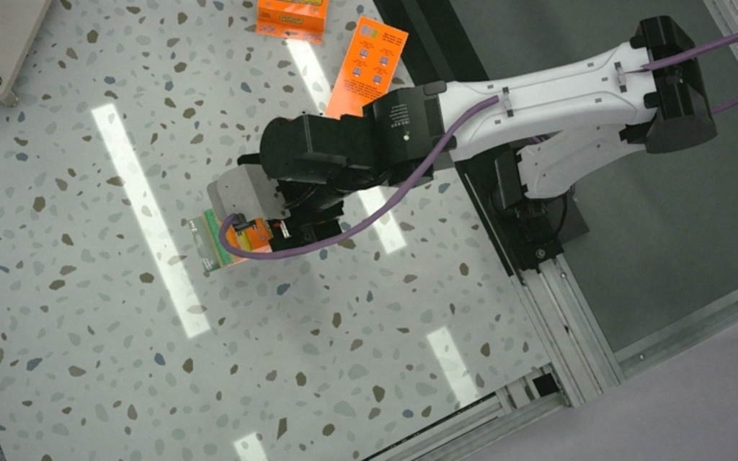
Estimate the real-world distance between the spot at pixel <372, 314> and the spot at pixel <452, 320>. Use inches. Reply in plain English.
Estimated: 4.5in.
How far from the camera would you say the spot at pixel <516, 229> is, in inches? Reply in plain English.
Maybe 39.4in.
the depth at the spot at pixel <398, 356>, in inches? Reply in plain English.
I'd estimate 38.0in.
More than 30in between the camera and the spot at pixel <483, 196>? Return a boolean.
True
